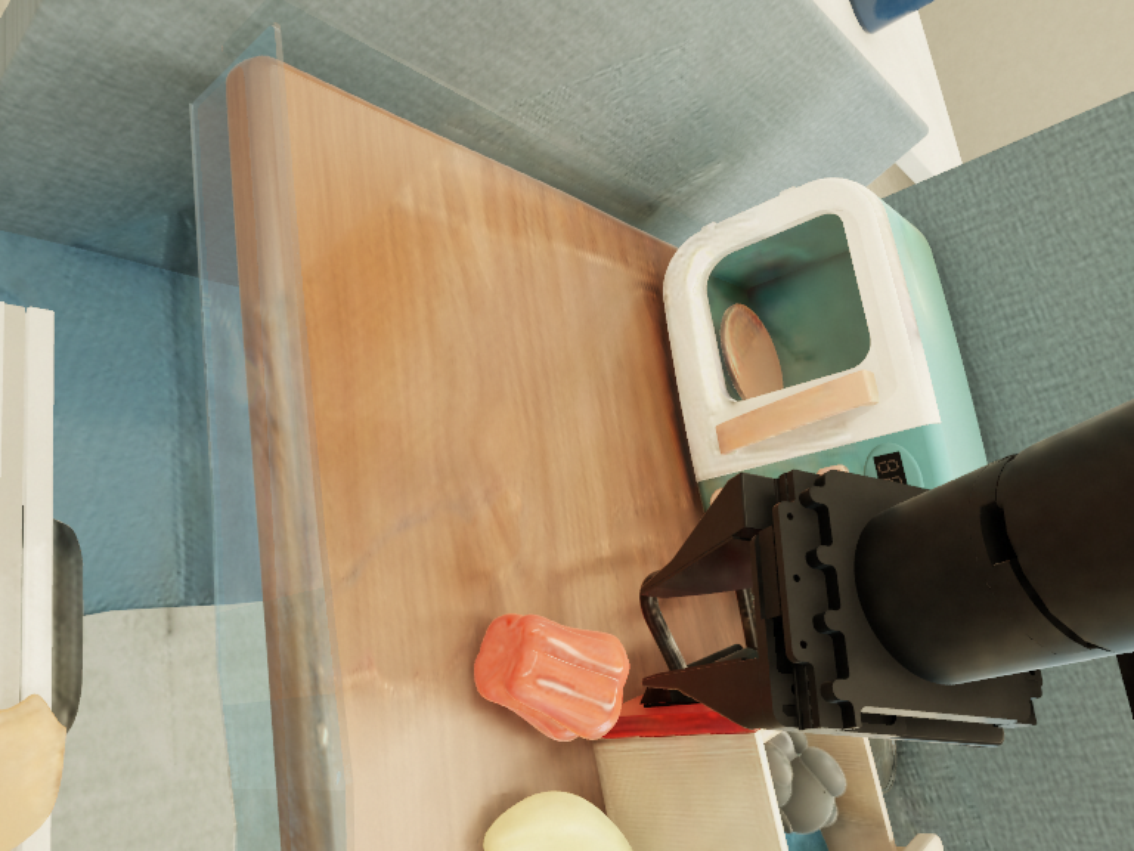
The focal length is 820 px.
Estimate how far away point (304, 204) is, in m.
0.339
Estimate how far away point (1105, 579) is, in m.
0.187
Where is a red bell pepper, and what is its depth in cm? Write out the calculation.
Location: (527, 655)
Edge pixels: (475, 659), (621, 697)
Size in the image = √((621 - 475)² + (697 - 659)²) = 151 px
True size ≈ 6.2 cm
Distance from the camera = focal length · true size / size in the image = 820 · 6.2 / 151 = 33.7 cm
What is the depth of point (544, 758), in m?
0.361
